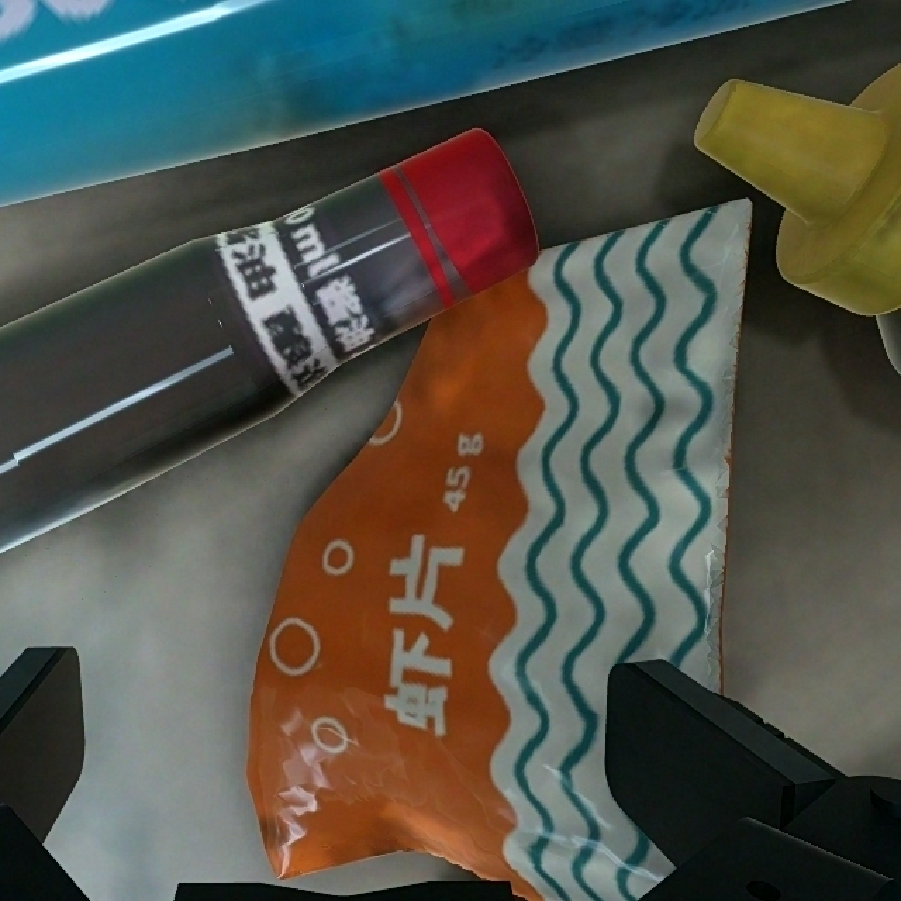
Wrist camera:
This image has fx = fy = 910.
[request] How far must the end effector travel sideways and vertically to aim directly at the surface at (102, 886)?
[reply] Left 5.4 cm, then down 6.4 cm
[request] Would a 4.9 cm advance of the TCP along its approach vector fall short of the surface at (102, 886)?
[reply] No
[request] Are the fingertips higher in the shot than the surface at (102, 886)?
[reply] Yes
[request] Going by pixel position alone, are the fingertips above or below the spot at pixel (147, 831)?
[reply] Above
